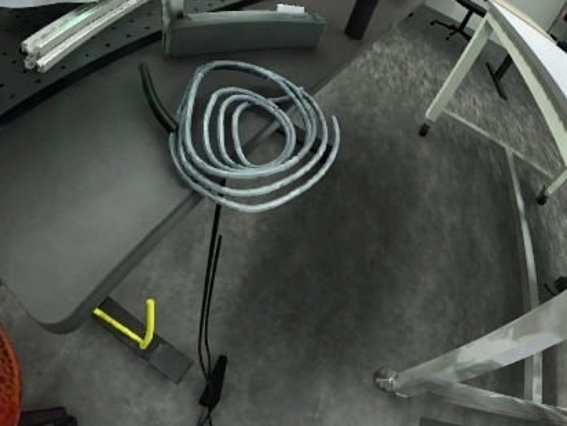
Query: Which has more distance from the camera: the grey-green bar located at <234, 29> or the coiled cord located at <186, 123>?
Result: The grey-green bar
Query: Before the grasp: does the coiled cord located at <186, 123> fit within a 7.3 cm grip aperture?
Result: No
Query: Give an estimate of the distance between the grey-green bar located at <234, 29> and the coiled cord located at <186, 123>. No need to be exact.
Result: 14 cm
